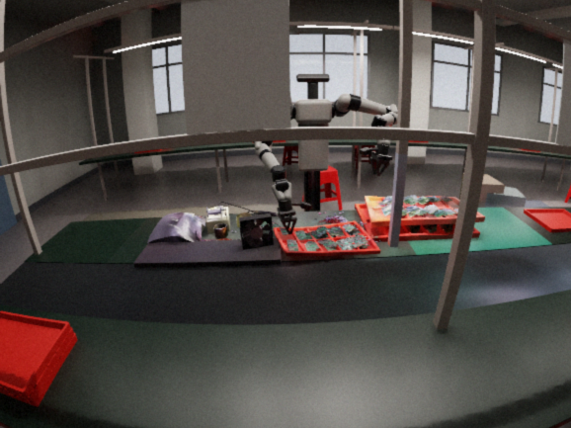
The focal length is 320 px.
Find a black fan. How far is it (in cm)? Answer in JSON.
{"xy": [249, 234], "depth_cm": 124.7}
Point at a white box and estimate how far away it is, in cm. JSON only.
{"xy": [223, 217], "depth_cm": 144.0}
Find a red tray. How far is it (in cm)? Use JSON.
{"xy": [369, 248], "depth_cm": 129.9}
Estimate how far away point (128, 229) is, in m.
1.485
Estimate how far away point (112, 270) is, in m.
1.136
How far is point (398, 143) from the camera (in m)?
1.137
